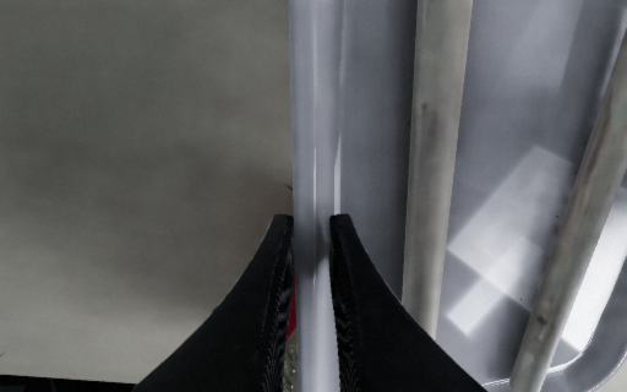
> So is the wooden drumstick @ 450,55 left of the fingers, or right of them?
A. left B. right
B
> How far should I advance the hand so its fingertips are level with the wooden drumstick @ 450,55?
1.3 cm.
